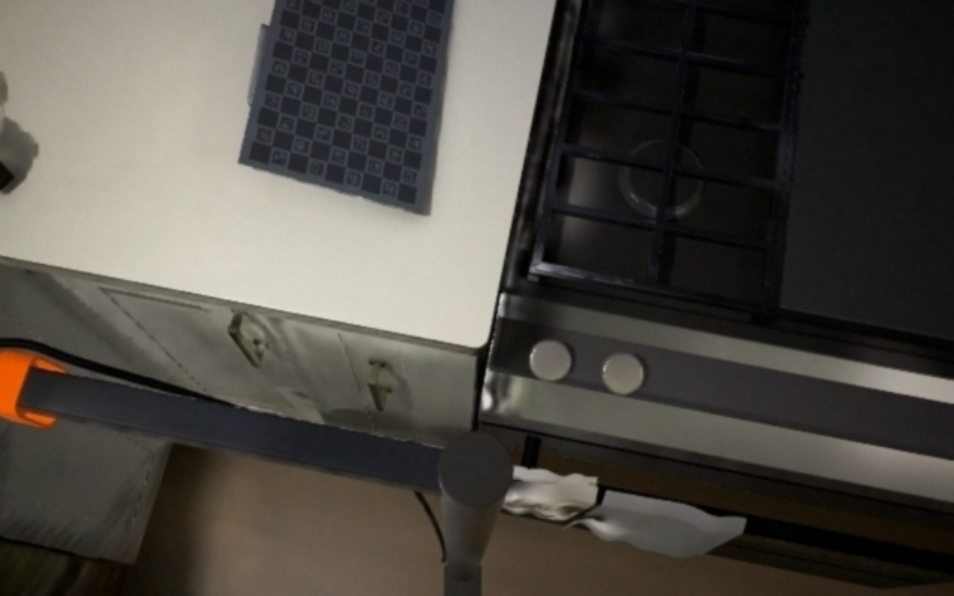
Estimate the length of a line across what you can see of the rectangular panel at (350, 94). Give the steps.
Physical span ~ 19.6 cm
Opposite edges: (250, 79), (438, 107)
Apparent span = sqrt((438 - 250)**2 + (107 - 79)**2) = 190 px
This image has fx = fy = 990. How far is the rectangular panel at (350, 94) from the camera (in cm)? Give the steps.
Depth = focal length * physical span / apparent span = 990 * 19.6 / 190 = 102.1 cm
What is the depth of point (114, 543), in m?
1.557
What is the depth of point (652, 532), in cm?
120.0
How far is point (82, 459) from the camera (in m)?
1.376
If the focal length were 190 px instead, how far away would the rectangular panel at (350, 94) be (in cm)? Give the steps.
Depth = focal length * physical span / apparent span = 190 * 19.6 / 190 = 19.6 cm
